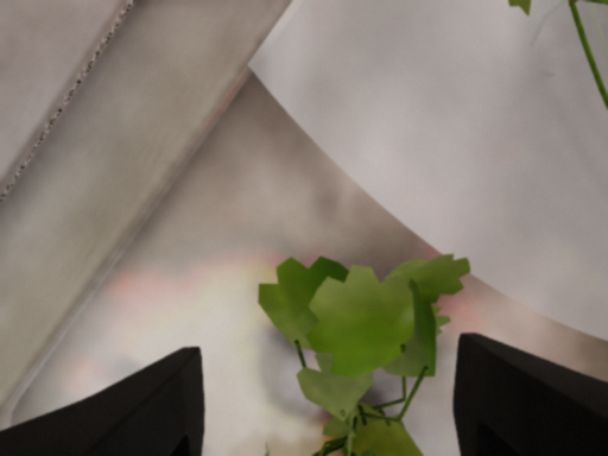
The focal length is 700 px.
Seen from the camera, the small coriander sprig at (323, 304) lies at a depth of 5.1 inches.
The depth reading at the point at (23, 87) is 3.7 inches.
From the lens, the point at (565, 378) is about 2.9 inches away.
